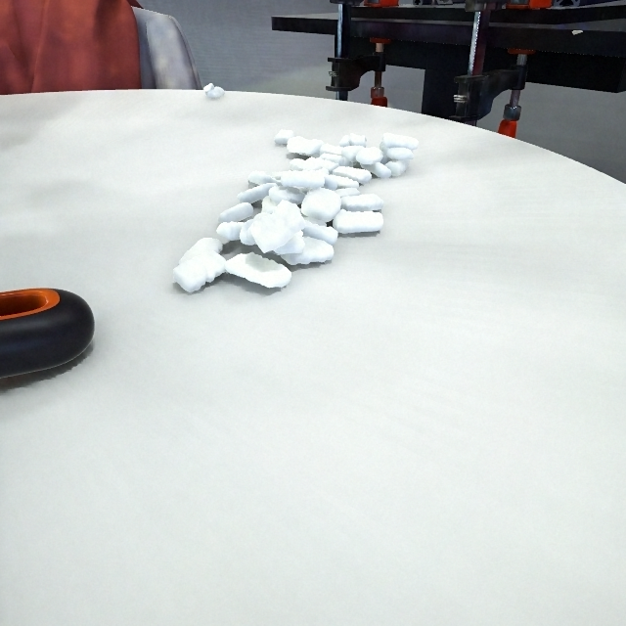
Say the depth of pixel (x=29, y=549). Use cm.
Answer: The camera is separated from pixel (x=29, y=549) by 13.0 centimeters.
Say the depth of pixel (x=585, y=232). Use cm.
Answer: The camera is separated from pixel (x=585, y=232) by 28.8 centimeters.
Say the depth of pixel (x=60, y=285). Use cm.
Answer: The camera is separated from pixel (x=60, y=285) by 24.4 centimeters.
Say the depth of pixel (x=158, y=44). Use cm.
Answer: The camera is separated from pixel (x=158, y=44) by 89.1 centimeters.
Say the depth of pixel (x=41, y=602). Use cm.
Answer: The camera is separated from pixel (x=41, y=602) by 11.9 centimeters.
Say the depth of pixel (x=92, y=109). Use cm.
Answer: The camera is separated from pixel (x=92, y=109) by 58.2 centimeters.
